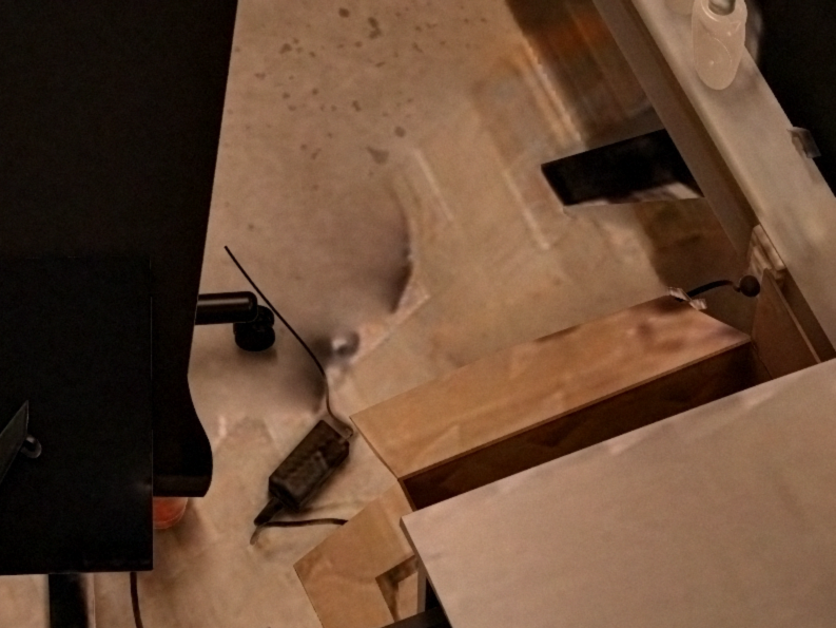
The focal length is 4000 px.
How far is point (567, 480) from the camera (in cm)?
371.4
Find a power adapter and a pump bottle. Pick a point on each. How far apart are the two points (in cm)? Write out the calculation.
Power adapter: at (323, 453), depth: about 467.9 cm
Pump bottle: at (711, 19), depth: about 437.2 cm
Difference in the image plane: about 63.7 cm
Depth difference = 467.9 - 437.2 = 30.7 cm
Distance = sqrt(difference in the image plane^2 + depth difference^2) = sqrt(63.7^2 + 30.7^2) = 70.7 cm
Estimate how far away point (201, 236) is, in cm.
410.6
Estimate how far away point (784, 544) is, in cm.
367.7
